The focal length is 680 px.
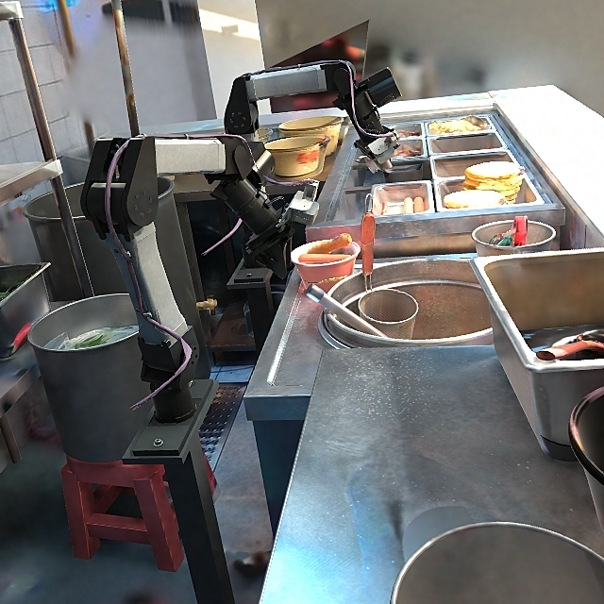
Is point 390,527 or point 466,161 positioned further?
point 466,161

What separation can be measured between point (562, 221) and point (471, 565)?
125.2 centimetres

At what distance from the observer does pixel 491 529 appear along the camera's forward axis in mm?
552

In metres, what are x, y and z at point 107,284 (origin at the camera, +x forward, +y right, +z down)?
(2.171, -0.624, -0.056)

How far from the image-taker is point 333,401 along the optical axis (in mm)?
934

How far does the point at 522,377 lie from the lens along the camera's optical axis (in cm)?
79.9

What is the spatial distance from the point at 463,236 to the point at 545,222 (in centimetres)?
19.5

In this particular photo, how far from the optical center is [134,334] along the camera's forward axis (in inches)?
67.19

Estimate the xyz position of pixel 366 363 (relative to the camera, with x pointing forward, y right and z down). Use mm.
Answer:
(1020, 97, 93)

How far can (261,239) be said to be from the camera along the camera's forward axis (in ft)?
3.982

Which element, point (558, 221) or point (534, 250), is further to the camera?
point (558, 221)

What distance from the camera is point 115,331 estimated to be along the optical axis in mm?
1975

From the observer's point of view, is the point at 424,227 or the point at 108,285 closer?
the point at 424,227

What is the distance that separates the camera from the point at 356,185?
2.468 m

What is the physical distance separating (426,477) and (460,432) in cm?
9.6

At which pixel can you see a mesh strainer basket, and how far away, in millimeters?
(390,305), 1597 millimeters

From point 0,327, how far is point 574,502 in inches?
60.23

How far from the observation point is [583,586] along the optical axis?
521mm
